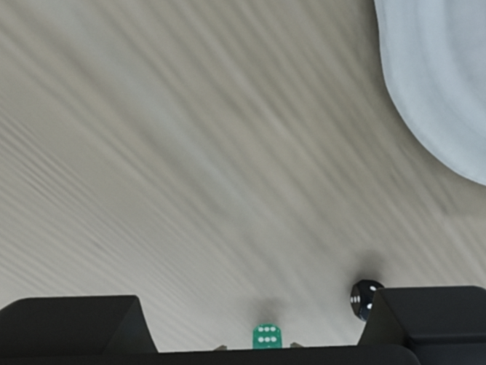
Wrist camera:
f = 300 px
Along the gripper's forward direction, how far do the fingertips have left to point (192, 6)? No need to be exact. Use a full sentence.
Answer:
Looking down the gripper's axis, the fingertips are behind point (192, 6) by 1 centimeter.
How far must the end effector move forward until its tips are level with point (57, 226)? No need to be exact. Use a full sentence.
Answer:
Measured along the approach axis, the fingertips are short of point (57, 226) by 1 centimeter.
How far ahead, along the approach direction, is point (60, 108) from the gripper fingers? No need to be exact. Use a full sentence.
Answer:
The gripper's remaining advance to be level with point (60, 108) is 1 centimeter.
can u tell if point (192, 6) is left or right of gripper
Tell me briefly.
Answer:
To reach point (192, 6), the hand has to go left.
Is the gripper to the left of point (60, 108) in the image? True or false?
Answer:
False.
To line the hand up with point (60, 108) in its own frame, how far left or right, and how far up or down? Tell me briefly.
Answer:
Go 7.2 cm to the left and 11.3 cm up.
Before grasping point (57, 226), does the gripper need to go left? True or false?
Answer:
True.
